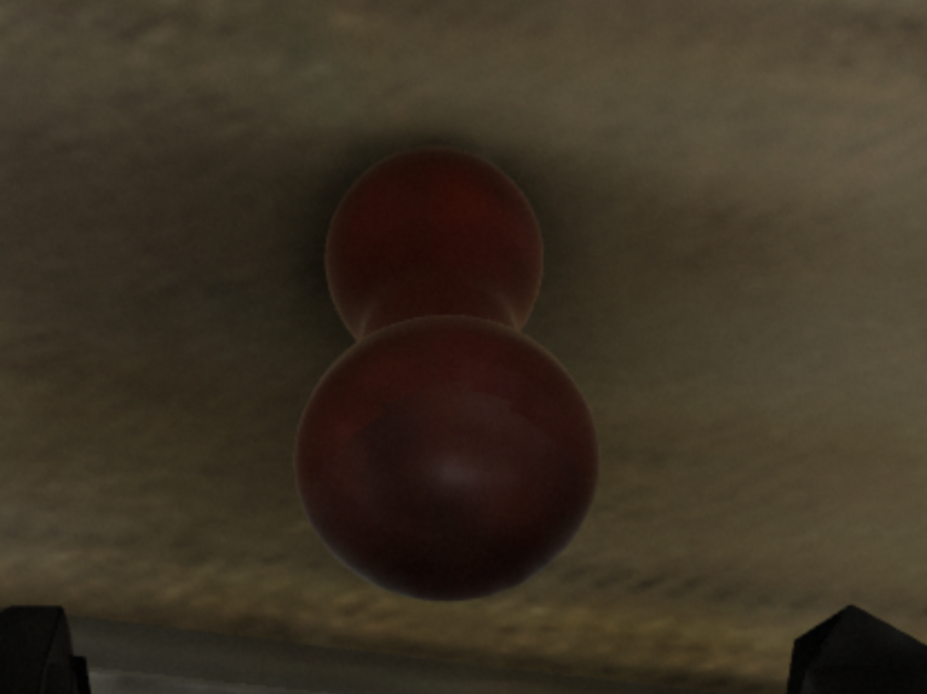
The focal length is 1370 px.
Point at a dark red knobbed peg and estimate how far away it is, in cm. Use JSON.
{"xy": [446, 240], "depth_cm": 14.4}
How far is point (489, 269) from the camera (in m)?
0.143
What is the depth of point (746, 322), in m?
0.172
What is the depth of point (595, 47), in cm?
15.4
